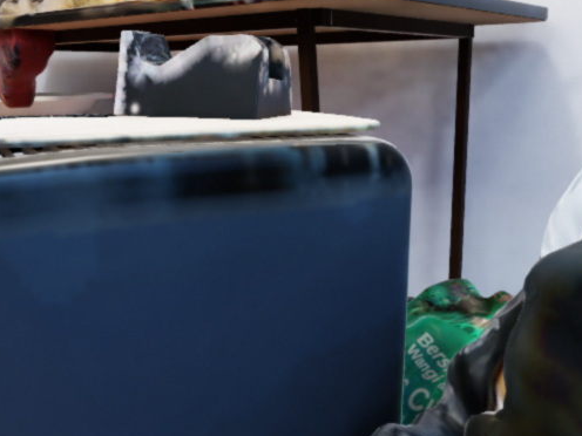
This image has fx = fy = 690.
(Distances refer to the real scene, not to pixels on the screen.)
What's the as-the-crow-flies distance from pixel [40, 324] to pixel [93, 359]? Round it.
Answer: 0.04 m.
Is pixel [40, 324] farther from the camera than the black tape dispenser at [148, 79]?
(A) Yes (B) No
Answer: (B)
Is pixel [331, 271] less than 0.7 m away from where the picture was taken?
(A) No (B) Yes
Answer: (B)
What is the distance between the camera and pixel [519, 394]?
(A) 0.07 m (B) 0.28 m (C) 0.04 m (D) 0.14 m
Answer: (B)
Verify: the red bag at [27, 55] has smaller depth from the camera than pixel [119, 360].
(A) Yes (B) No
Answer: (B)
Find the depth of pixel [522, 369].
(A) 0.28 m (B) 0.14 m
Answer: (A)
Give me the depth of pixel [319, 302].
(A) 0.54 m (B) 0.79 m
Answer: (A)
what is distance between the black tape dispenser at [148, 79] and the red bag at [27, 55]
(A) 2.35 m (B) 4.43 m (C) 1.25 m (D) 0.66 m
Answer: (D)
